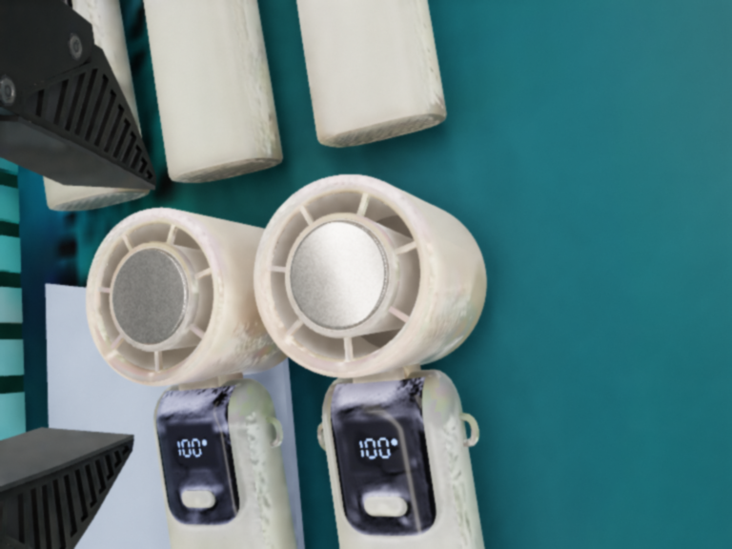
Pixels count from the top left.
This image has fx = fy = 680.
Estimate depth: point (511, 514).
Seen from the camera, point (511, 514) lies at a depth of 0.215 m.
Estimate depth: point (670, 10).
Seen from the camera, point (670, 10) lies at a depth of 0.208 m.
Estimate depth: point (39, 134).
Seen from the camera, point (39, 134) lies at a depth of 0.138 m.
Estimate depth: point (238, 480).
Seen from the camera, point (238, 480) lies at a depth of 0.210 m.
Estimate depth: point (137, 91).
Seen from the camera, point (137, 91) lies at a depth of 0.296 m.
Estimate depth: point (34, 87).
Seen from the camera, point (34, 87) lies at a depth of 0.132 m.
